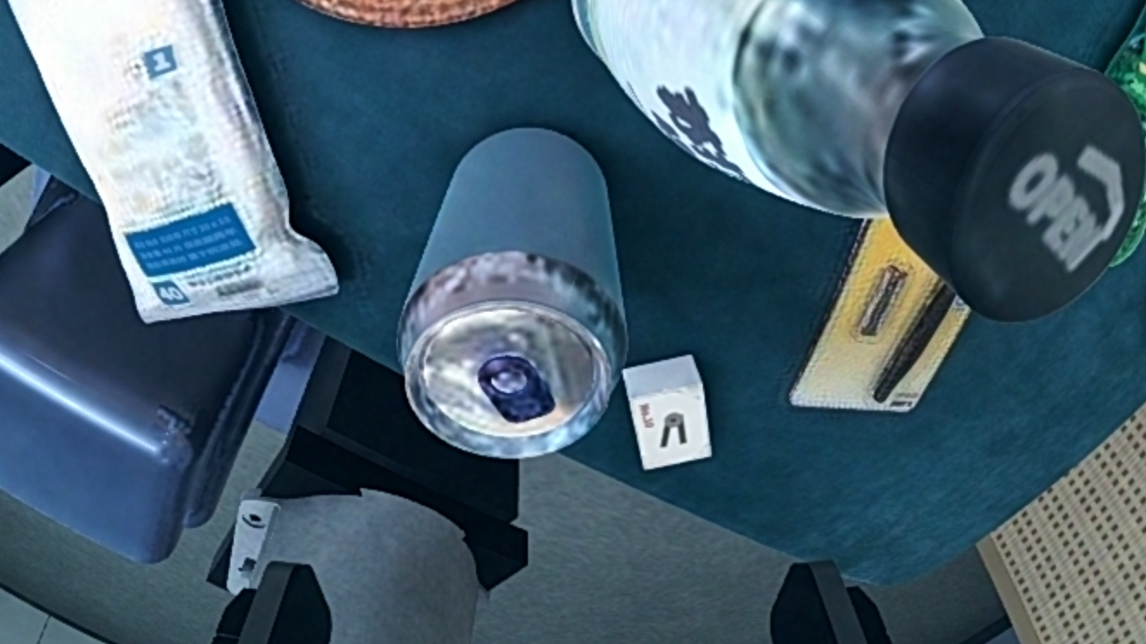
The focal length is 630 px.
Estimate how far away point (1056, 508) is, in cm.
73.4
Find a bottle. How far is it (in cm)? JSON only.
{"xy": [852, 23], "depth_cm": 6.9}
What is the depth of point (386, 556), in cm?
32.5
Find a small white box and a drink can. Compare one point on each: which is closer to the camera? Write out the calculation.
Small white box: at (662, 423), depth ≈ 31.3 cm
Drink can: at (530, 348), depth ≈ 16.1 cm
Comparison: 16.1 < 31.3
Answer: drink can
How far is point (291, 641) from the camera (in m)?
0.087
